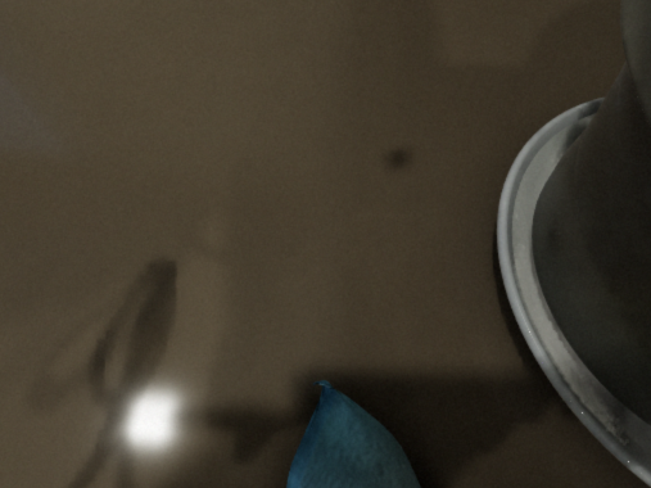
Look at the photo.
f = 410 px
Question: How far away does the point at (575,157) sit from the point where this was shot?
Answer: Roughly 16.0cm

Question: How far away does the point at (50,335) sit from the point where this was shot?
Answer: Roughly 16.9cm

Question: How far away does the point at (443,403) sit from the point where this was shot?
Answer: Roughly 17.4cm

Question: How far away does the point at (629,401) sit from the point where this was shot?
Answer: Roughly 15.2cm

